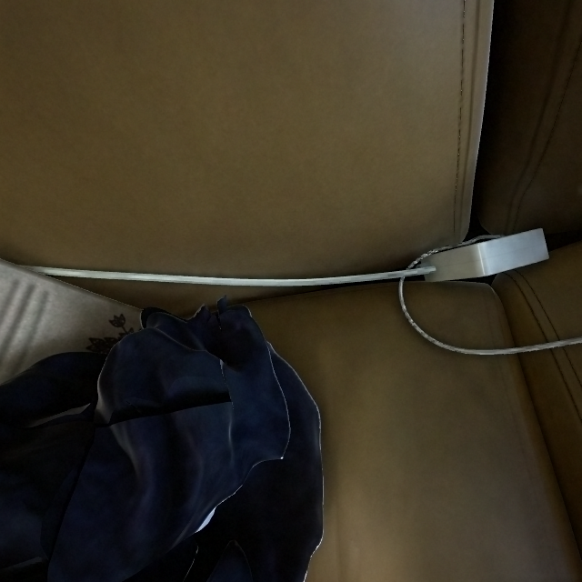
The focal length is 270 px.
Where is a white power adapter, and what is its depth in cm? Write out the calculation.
Pixel: (475, 260)
Edge pixels: (477, 242), (486, 276)
Size in pixels = sqrt((486 - 477)**2 + (276 - 242)**2) = 35 px
True size ~ 2.8 cm
Distance from the camera = focal length * true size / size in pixels = 270 * 2.8 / 35 = 21.6 cm
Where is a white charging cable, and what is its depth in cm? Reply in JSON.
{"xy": [577, 339], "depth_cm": 16.4}
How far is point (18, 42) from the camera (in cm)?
10.7
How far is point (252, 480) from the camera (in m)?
0.175
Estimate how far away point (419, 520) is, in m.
0.187
